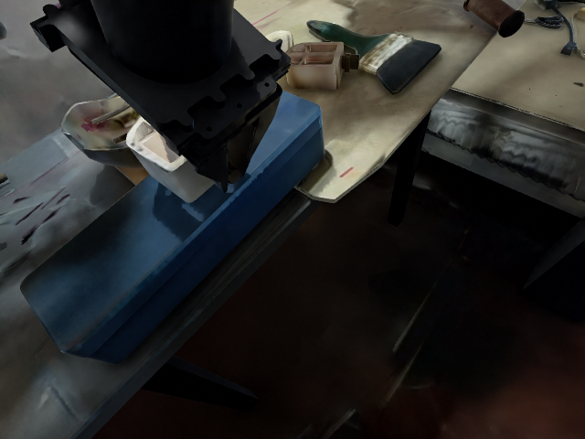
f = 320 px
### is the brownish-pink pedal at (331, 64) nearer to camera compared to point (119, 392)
Nope.

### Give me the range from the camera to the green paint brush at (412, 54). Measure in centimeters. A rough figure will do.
About 43 cm.

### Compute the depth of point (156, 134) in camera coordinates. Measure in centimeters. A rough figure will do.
About 25 cm.

